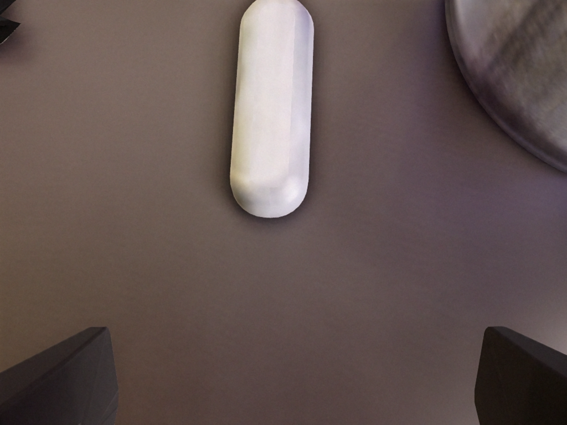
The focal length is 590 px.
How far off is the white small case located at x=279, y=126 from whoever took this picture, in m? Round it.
0.17m.
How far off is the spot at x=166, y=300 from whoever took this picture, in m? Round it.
0.18m.
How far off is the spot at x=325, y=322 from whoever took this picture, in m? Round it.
0.17m.
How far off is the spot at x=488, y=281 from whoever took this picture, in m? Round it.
0.18m.
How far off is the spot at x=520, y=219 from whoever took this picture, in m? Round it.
0.18m.
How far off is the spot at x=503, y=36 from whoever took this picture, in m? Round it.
0.16m.
